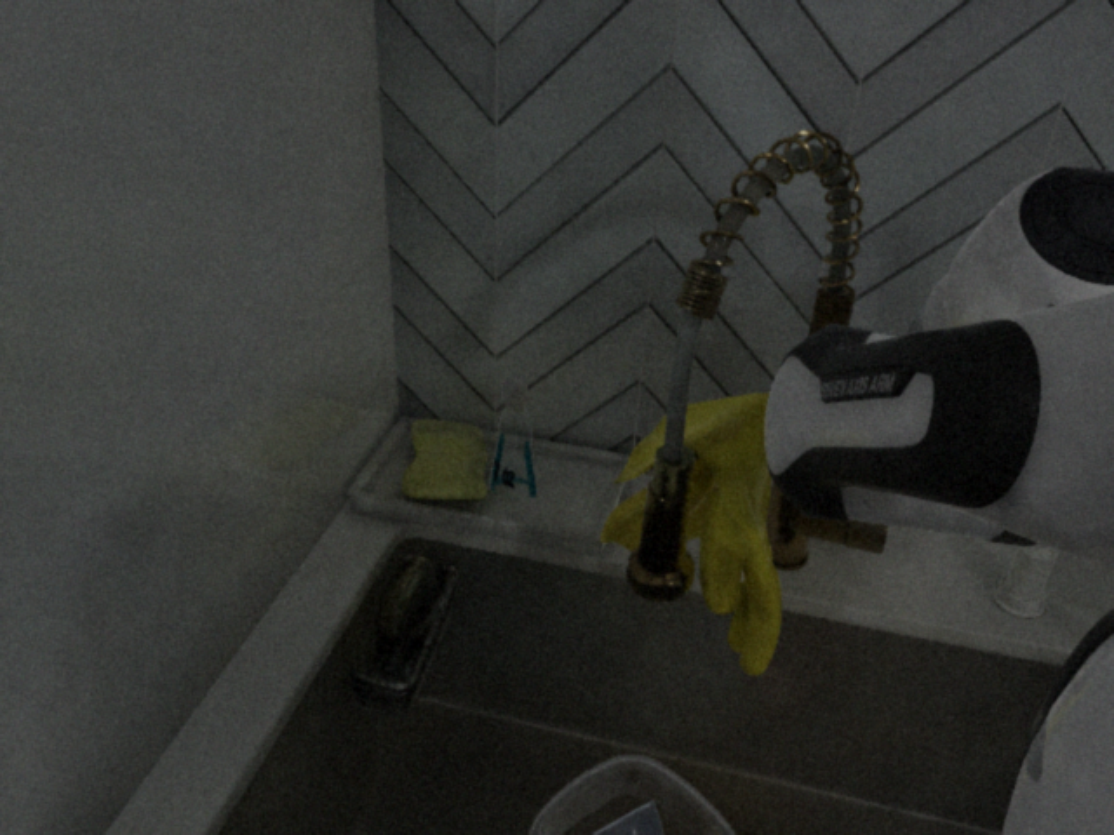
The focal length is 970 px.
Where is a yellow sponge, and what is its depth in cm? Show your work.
Pixel: (462, 454)
Edge pixels: (414, 460), (486, 460)
Size in pixels = 486 - 414 = 72 px
True size ~ 7.1 cm
Depth = focal length * true size / size in pixels = 970 * 7.1 / 72 = 95.7 cm
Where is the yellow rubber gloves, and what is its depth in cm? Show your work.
Pixel: (738, 501)
Edge pixels: (725, 398), (742, 669)
Size in pixels = sqrt((742 - 725)**2 + (669 - 398)**2) = 272 px
True size ~ 20.7 cm
Depth = focal length * true size / size in pixels = 970 * 20.7 / 272 = 73.8 cm
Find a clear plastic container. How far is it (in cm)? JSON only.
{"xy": [691, 809], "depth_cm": 90.7}
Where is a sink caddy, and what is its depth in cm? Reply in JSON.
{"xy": [395, 698], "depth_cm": 84.4}
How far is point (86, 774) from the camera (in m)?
0.610
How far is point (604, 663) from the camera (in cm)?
95.1
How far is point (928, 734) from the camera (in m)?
0.894
